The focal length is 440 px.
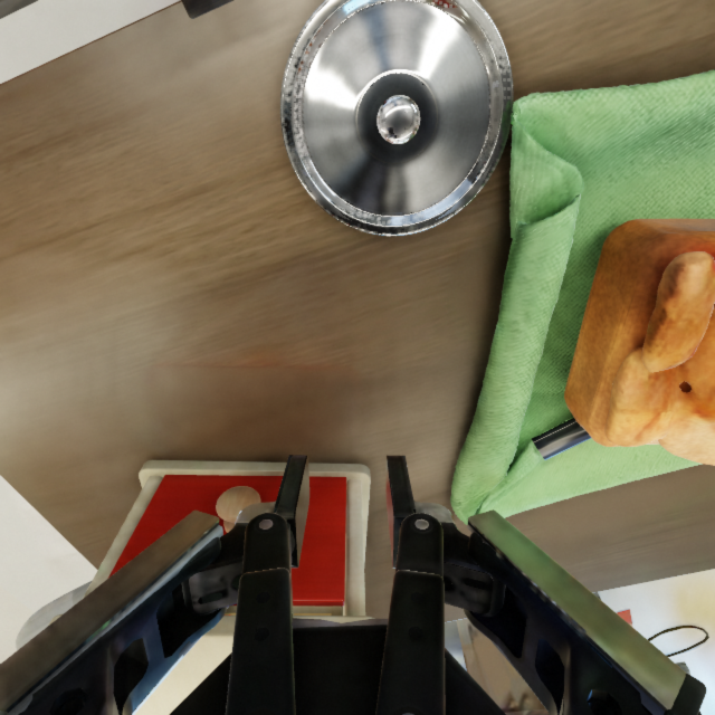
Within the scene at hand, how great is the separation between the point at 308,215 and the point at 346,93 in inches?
2.08

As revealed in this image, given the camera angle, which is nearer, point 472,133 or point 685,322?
point 685,322

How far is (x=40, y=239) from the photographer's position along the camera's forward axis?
8.29 inches

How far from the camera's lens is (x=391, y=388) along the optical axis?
0.840 ft

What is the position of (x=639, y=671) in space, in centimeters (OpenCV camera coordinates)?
(5.4, 6.0, 8.3)

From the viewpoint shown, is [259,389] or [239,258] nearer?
[239,258]

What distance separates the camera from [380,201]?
20.3cm

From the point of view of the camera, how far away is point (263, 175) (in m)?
0.198

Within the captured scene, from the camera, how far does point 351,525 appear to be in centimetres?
24.8

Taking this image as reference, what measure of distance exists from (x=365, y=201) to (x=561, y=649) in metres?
0.178

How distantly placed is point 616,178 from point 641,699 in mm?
197

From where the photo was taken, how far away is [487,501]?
283 millimetres

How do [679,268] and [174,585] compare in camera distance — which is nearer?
[174,585]

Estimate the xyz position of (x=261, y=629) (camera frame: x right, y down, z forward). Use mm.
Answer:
(-20, 57, 91)

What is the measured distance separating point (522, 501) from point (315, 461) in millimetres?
137

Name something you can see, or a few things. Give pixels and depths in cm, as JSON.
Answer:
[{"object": "silver pot lid", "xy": [418, 130], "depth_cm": 18.6}]

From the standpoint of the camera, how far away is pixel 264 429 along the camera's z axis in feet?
0.887

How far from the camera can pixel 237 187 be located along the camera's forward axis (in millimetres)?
200
